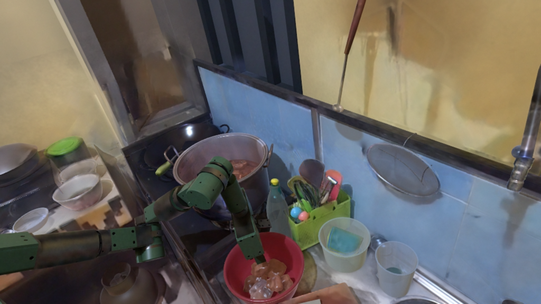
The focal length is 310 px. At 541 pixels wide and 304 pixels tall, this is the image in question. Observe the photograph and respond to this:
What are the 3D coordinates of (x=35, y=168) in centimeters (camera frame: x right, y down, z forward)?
(-100.4, 7.1, 130.8)

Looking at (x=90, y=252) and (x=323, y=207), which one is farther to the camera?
(x=323, y=207)

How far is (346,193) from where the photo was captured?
0.870 metres

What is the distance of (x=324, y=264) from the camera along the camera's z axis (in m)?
0.830

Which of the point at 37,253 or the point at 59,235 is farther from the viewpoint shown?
the point at 59,235

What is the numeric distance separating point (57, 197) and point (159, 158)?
0.400 metres

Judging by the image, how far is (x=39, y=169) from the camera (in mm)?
1294

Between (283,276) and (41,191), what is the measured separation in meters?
1.008

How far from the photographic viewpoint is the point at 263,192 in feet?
3.164

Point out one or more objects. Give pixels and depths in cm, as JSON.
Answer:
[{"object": "green utensil holder basket", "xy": [313, 219], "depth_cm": 82.3}, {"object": "hanging strainer", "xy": [410, 165], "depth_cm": 65.0}, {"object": "translucent plastic cup", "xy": [395, 263], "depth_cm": 76.0}, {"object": "hanging ladle", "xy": [339, 107], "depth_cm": 69.0}]

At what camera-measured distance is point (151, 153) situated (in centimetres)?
128.8

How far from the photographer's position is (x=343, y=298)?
690 mm

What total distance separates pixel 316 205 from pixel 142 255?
1.497ft

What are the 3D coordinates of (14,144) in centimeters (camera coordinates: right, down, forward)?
(-107.3, -3.0, 127.9)

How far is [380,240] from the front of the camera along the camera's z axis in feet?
2.664

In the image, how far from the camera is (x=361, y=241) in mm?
785

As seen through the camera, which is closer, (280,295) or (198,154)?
(280,295)

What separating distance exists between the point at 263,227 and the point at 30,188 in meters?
1.019
